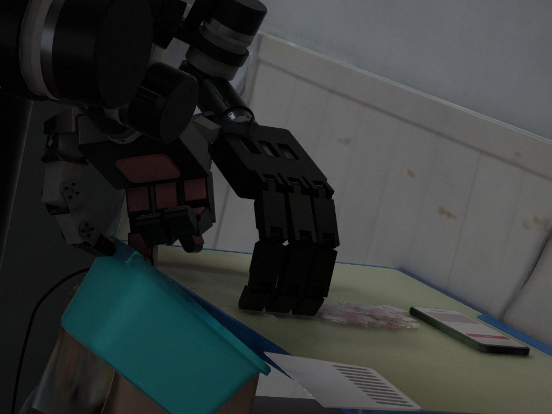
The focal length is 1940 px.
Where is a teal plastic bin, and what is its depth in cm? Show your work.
Location: (168, 364)
Opposite edges: (85, 277), (232, 397)
Span in the image = √((232 - 85)² + (397 - 277)²) = 190 px
Physical span ≈ 20.5 cm
Distance from the camera = focal length × physical span / span in the image = 1940 × 20.5 / 190 = 209.3 cm
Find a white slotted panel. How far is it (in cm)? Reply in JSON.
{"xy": [367, 388], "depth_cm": 199.0}
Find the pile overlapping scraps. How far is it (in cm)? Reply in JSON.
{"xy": [362, 323], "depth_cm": 228.1}
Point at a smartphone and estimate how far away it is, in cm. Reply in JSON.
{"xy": [465, 325], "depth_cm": 236.9}
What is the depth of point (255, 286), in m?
2.203
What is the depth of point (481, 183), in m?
2.547
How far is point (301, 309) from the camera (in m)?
2.251
